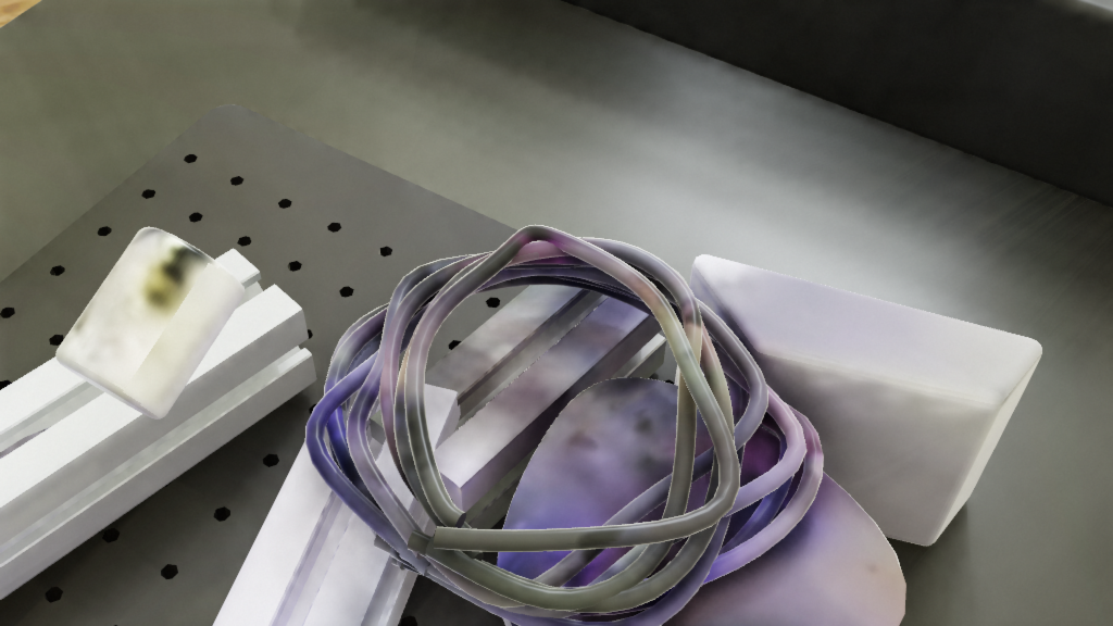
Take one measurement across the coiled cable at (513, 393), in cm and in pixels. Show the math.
Physical size: about 13.2 cm
Edges: (409, 272), (691, 598)
Size in the image = sqrt((691 - 409)^2 + (598 - 272)^2) = 431 px
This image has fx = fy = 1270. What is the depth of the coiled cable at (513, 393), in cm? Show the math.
Distance = focal length * physical size / size in the image = 1270 * 13.2 / 431 = 38.9 cm
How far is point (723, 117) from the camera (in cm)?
58.2
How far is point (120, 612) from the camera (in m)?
0.400
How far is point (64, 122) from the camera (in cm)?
57.1
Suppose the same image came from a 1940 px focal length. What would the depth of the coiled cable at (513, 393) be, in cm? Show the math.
Distance = focal length * physical size / size in the image = 1940 * 13.2 / 431 = 59.4 cm
